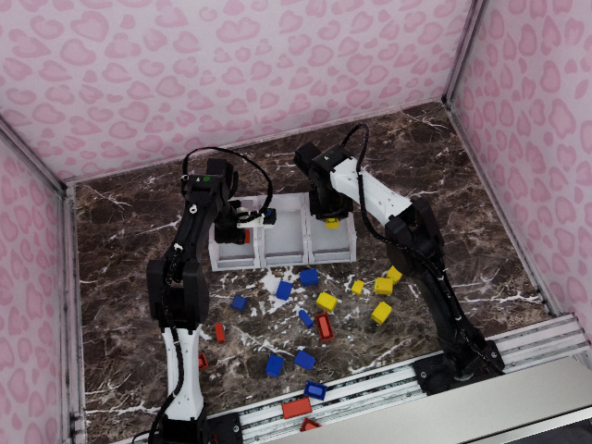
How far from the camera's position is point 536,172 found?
1.178 meters

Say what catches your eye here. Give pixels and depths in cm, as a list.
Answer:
- long red toy brick (326, 324): 115.3 cm

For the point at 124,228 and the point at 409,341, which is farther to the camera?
the point at 124,228

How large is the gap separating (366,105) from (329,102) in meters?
0.127

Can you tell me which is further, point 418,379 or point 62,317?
point 62,317

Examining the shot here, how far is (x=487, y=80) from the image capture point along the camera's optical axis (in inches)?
50.79

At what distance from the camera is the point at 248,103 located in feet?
4.396

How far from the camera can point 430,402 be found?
0.775 ft

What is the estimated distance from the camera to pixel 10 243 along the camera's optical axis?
115.0 cm

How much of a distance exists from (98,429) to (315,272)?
0.604 m

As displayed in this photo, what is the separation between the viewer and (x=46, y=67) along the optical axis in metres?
1.094

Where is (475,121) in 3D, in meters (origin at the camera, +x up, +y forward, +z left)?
(0.296, 1.408, -0.530)

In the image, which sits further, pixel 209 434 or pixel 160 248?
pixel 160 248

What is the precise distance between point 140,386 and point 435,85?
116.0cm

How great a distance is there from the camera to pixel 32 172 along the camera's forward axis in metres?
1.331

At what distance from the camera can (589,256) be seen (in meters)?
1.058

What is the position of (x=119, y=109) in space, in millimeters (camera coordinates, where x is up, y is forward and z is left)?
(286, 1250, 447)

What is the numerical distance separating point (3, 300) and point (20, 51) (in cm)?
53.1
